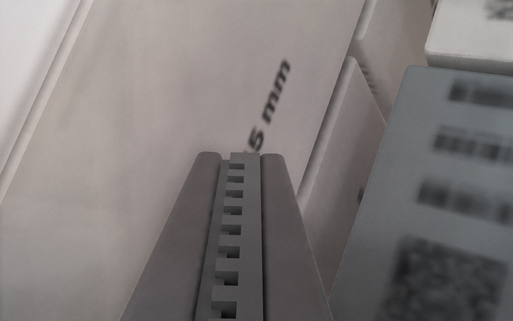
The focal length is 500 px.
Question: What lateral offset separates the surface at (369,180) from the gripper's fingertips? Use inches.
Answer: To line the gripper up with the surface at (369,180), it needs to move 1.2 in right.

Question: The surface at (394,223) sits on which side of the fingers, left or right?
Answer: From the hand's current position, the surface at (394,223) is to the right.

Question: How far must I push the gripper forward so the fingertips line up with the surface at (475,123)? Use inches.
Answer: Along the gripper's pointing direction, the surface at (475,123) lies ahead of the fingertips by 2.0 in.

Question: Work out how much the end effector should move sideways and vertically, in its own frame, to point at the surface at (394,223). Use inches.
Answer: To line the gripper up with the surface at (394,223) in its own frame, it should move 1.4 in right and 0.9 in down.

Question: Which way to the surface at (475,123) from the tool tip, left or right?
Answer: Relative to my fingers, the surface at (475,123) is on my right.

